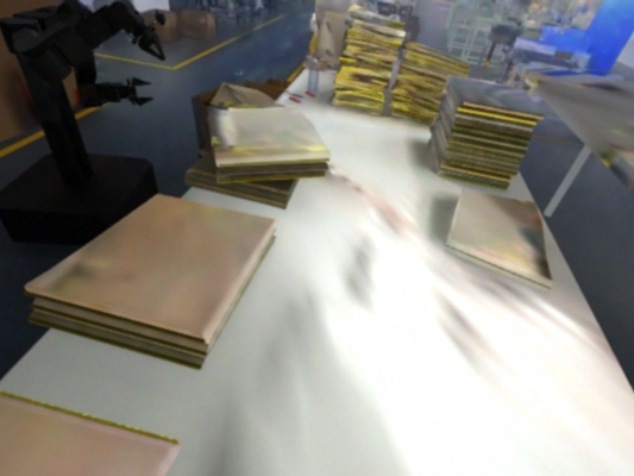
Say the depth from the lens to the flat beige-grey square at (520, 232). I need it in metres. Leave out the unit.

1.13

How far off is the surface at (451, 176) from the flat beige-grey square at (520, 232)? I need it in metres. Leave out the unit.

0.44

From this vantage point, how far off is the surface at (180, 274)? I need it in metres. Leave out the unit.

0.80

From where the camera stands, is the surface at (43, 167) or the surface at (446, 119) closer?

surface at (446, 119)

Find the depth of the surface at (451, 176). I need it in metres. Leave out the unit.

1.48

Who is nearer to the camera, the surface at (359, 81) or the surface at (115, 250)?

surface at (115, 250)

